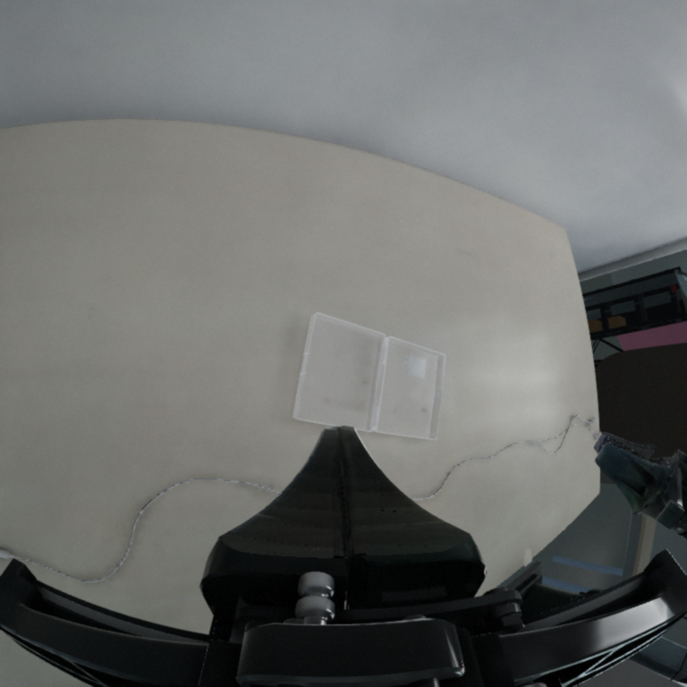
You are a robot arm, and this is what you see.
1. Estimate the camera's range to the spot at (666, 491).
198 millimeters
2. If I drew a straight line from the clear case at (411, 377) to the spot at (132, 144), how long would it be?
420 millimeters
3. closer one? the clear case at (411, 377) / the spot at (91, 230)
The spot at (91, 230)
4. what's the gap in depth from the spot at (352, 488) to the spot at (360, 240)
327 millimeters
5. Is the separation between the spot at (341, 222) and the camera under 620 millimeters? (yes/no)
Yes
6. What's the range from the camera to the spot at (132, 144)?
284 millimeters
